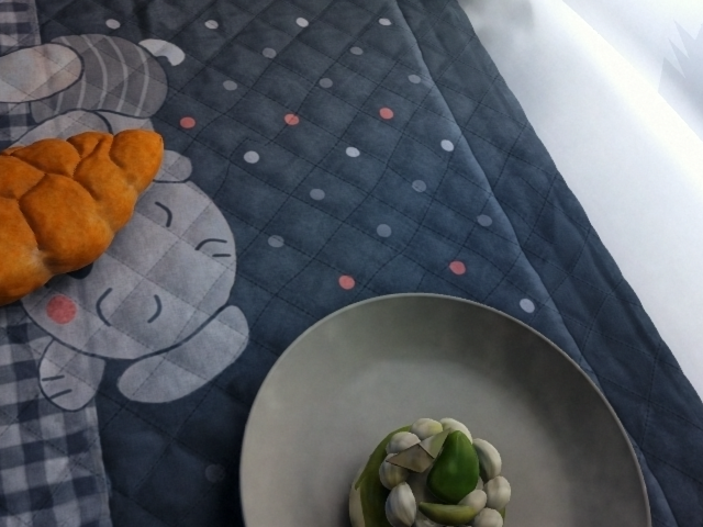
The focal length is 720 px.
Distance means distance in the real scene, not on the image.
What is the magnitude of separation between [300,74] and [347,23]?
72mm

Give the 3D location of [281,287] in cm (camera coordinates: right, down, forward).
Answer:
(-4.0, 1.3, 40.6)

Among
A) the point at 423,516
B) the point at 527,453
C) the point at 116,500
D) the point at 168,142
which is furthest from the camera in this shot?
the point at 168,142

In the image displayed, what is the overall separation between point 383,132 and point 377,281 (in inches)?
4.77

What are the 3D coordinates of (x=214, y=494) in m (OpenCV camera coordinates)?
(-0.064, 0.109, 0.335)

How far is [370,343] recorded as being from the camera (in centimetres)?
38.3

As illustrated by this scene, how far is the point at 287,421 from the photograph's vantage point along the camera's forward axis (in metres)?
0.349

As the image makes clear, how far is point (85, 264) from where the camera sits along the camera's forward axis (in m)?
0.369

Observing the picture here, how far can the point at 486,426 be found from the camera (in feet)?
1.244

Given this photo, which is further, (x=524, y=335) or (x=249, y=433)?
(x=524, y=335)

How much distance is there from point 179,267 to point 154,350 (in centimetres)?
5.2

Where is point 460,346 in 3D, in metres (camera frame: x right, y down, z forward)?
(0.060, 0.046, 0.395)

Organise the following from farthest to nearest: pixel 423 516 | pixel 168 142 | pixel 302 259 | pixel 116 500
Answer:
pixel 168 142
pixel 302 259
pixel 116 500
pixel 423 516

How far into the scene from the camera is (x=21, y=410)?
1.109ft

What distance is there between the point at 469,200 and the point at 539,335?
116 millimetres

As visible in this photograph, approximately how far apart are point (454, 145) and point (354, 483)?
0.253 metres

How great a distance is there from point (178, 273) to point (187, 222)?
1.45 inches

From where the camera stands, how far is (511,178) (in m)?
0.489

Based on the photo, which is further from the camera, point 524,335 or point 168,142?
point 168,142

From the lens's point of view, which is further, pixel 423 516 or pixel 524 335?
pixel 524 335

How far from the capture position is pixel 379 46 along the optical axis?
539 millimetres

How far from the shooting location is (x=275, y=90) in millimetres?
489

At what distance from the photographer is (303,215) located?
0.435 meters
